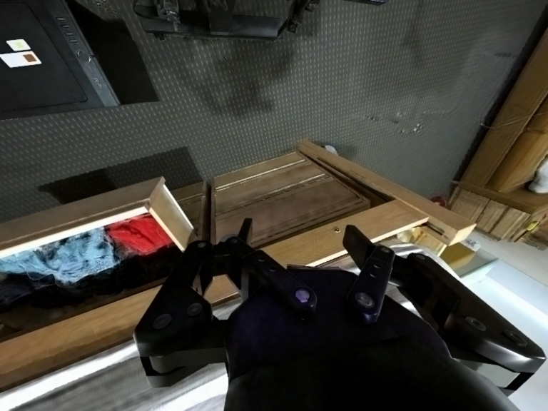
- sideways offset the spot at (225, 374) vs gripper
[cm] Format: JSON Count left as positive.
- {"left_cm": 10.7}
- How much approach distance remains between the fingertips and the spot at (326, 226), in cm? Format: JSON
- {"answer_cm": 32.1}
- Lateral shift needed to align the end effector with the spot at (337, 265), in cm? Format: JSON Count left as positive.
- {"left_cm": -14.4}
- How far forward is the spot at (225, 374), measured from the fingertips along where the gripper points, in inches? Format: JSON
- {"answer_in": 0.6}
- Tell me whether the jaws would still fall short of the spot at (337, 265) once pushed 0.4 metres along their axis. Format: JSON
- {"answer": false}
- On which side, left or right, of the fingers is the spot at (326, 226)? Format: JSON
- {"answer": "right"}
